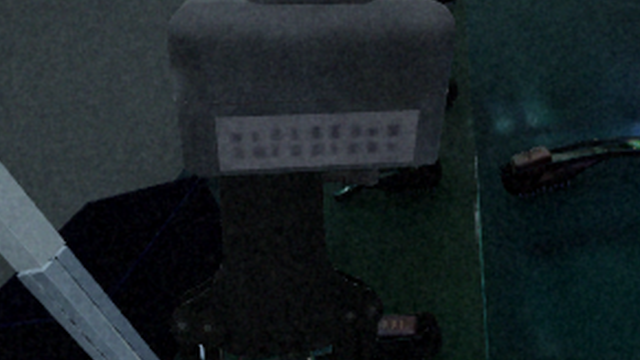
- distance the point at x=588, y=99 and the point at x=557, y=25
A. 0.758 meters B. 1.285 meters C. 0.448 meters D. 0.264 meters
- C.
- For my depth test, please say which of the point at x=588, y=99 and the point at x=557, y=25 is the farther object.
A. the point at x=557, y=25 B. the point at x=588, y=99
- A.
- quick check: the point at x=605, y=304 or the point at x=330, y=124 closer to cam?
A. the point at x=605, y=304 B. the point at x=330, y=124
- B.
- Seen from the camera, which is farther off, the point at x=328, y=163 or the point at x=249, y=306?
A. the point at x=328, y=163 B. the point at x=249, y=306
- B.
- Estimate how far from the lens the point at x=467, y=58 is.
A. 2.380 meters B. 1.319 meters
- B.
